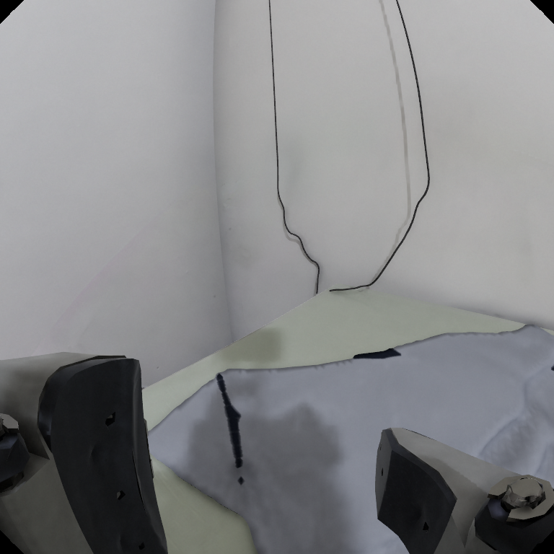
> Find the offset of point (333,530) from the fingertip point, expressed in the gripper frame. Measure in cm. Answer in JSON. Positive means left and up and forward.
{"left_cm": -3.6, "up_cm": -9.8, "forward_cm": 5.3}
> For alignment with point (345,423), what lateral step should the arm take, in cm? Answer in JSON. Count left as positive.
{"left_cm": -5.9}
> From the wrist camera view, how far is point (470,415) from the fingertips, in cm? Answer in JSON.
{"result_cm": 21.7}
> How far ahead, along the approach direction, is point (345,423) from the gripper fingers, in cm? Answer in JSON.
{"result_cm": 13.7}
